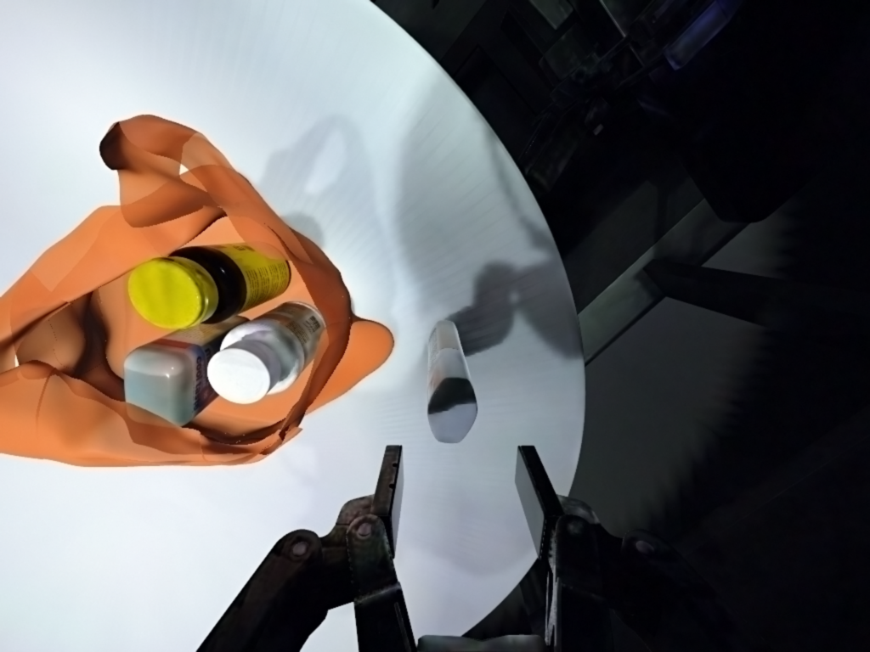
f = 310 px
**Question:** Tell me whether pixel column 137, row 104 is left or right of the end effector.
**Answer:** Left.

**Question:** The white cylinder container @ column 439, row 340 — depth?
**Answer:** 0.243 metres.

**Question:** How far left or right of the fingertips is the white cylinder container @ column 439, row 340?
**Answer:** 0.008 metres to the left.

